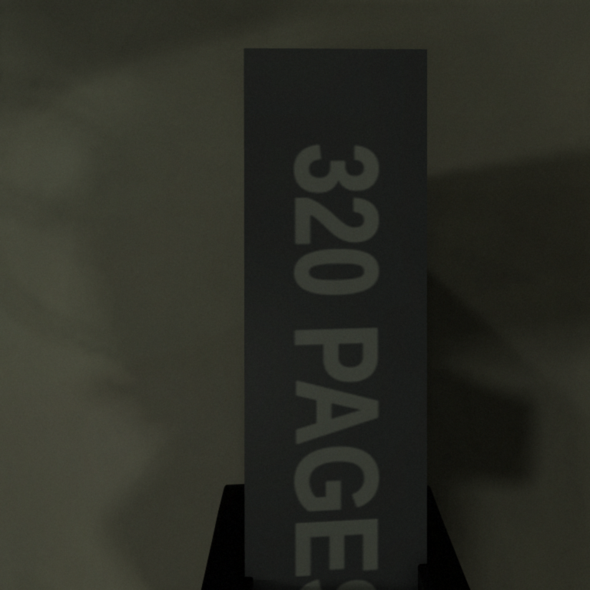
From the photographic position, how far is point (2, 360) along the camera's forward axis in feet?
0.802

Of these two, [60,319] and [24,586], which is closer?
[60,319]

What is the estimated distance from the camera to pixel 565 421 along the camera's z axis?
17.3 cm

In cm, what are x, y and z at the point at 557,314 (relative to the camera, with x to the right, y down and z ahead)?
(8.6, 0.6, 17.1)

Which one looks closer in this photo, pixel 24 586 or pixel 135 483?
pixel 135 483

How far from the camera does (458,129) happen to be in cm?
17.5

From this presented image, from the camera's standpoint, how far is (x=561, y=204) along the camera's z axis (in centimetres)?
16.9

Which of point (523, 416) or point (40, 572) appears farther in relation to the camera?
point (40, 572)

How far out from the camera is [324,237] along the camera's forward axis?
77mm

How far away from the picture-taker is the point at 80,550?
239mm

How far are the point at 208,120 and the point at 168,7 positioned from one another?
0.054 m

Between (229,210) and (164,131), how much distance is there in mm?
43

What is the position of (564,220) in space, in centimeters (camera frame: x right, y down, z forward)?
(8.7, -2.4, 17.0)

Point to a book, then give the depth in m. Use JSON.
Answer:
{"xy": [343, 479], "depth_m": 0.077}

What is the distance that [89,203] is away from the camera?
0.221m

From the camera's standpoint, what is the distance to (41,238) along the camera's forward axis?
0.231 m

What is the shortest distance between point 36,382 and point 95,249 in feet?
0.230
